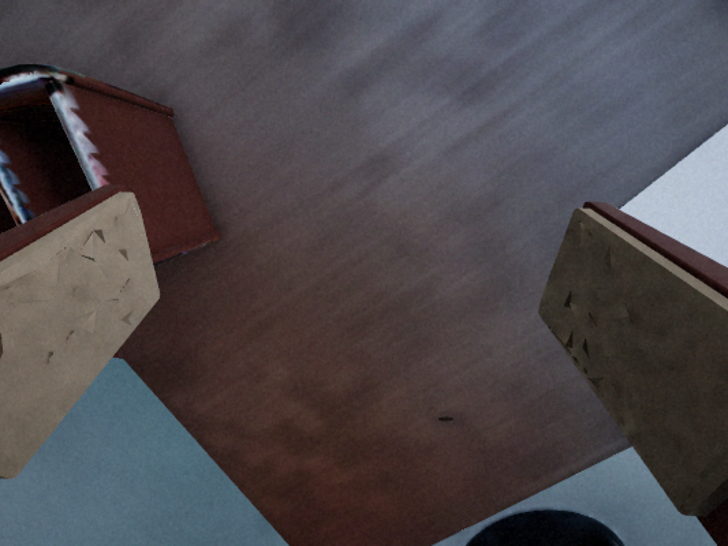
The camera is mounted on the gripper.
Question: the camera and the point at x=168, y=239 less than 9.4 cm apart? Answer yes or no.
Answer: No.

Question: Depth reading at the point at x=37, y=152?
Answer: 19.6 cm.

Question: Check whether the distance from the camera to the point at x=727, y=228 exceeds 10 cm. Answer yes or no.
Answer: Yes.

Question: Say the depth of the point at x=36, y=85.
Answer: 16.0 cm.

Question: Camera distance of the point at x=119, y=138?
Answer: 19.6 cm.

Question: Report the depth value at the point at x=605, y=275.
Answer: 5.8 cm.

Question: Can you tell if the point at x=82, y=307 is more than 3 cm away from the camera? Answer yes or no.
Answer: Yes.

